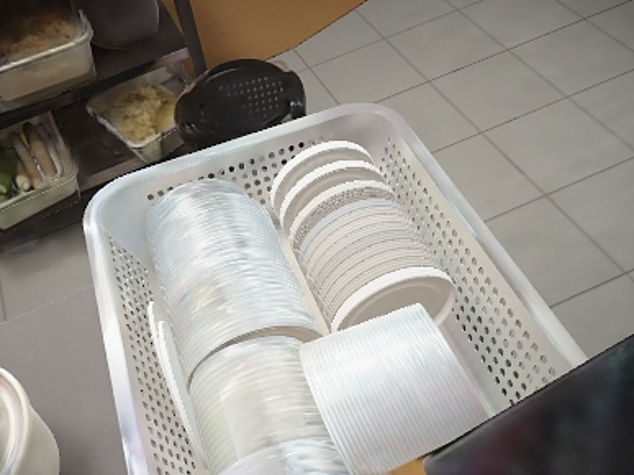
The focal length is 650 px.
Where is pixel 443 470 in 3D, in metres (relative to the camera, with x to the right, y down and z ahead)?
(0.052, 0.097, 0.278)

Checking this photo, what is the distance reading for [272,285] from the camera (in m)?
0.57

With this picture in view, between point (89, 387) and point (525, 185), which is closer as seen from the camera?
point (89, 387)

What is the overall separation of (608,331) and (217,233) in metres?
1.27

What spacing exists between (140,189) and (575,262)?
1338 mm

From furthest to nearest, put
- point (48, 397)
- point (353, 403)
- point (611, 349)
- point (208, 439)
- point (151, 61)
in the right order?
1. point (151, 61)
2. point (48, 397)
3. point (208, 439)
4. point (353, 403)
5. point (611, 349)

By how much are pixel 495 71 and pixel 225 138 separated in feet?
3.62

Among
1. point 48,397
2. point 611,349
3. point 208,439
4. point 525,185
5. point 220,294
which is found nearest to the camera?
point 611,349

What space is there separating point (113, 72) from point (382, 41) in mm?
1105

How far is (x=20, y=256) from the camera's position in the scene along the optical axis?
6.295ft

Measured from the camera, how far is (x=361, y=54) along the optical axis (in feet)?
7.80

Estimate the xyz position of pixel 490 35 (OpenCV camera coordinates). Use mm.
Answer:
(603, -712, 2367)

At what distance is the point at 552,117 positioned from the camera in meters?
2.07

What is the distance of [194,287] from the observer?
57.5 centimetres

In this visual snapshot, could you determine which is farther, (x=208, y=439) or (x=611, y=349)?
(x=208, y=439)

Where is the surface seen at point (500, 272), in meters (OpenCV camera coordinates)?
(0.154, 0.030, 0.575)

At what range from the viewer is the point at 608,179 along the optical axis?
1.89 metres

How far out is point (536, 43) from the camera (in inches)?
90.89

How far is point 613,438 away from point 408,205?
45.3 centimetres

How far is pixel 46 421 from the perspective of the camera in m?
0.64

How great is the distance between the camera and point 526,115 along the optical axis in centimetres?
208.7

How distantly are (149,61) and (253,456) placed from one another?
142.8 cm

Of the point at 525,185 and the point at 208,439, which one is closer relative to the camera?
the point at 208,439
